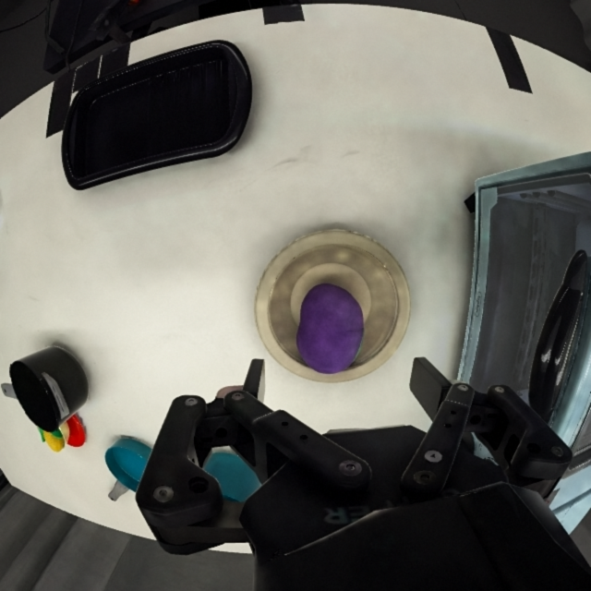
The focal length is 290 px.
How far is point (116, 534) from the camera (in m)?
0.55
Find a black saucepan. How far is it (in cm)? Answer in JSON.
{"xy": [53, 372], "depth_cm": 28.7}
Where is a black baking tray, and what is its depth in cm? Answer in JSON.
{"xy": [124, 119], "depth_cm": 27.6}
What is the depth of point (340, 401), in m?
0.35
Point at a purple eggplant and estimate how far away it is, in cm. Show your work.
Position in the image: (334, 333)
Edge pixels: (324, 373), (337, 286)
Size in the image = √((337 - 324)² + (373 - 286)²) = 88 px
Real size ≈ 8.4 cm
Distance = focal length · real size / size in the image = 290 · 8.4 / 88 = 27.7 cm
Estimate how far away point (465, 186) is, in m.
0.29
